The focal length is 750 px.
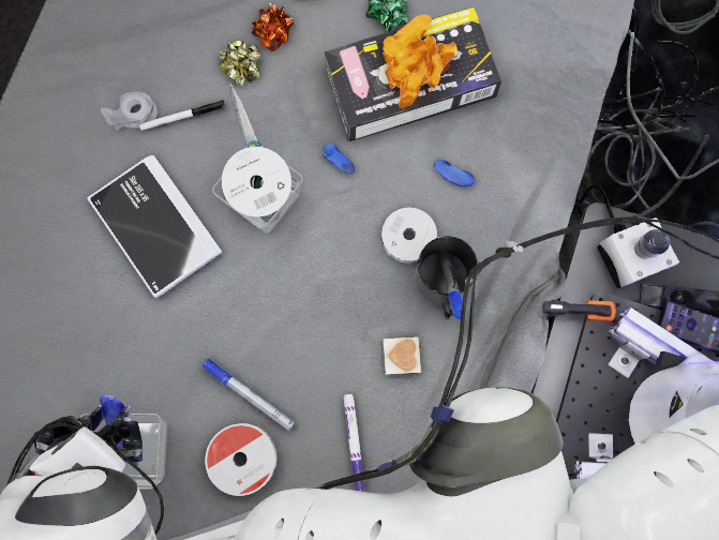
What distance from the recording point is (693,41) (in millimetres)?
1993

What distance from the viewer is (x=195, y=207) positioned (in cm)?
115.2

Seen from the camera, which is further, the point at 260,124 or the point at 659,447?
the point at 260,124

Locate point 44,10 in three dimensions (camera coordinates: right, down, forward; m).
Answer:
(-0.521, -0.430, 1.223)

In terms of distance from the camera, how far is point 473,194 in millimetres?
1154

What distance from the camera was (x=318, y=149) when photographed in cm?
117.1

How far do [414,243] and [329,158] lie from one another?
0.190 m

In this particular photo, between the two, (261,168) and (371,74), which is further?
(371,74)

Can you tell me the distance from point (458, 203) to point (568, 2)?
386mm

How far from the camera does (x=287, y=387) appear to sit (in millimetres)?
1095

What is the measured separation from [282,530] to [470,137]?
763mm

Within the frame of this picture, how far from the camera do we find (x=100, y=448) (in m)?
0.788

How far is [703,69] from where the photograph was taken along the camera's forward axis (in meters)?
1.977

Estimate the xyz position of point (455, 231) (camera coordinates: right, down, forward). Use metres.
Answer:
(0.146, -0.058, 1.139)

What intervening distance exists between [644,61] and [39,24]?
1.493 meters

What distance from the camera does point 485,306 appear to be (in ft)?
3.644

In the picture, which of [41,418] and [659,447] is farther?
[41,418]
